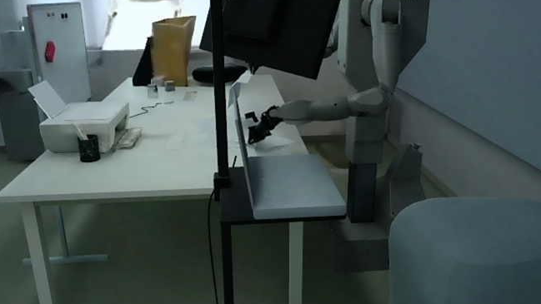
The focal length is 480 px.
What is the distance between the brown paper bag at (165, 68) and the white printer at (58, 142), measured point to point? Around 1.60 m, point to point.
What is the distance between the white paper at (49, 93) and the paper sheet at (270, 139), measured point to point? Around 1.06 m, point to point.
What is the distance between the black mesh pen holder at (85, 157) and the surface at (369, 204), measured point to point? Around 1.43 m, point to point.
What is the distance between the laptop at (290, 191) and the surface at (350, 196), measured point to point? Around 1.30 m, point to point.
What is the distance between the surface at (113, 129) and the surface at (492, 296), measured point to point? Around 1.65 m, point to point.
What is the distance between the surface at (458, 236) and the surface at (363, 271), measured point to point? Around 0.95 m, point to point.
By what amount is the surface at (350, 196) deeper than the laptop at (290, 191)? About 1.24 m further away.
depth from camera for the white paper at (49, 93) Estimated at 2.27 m.
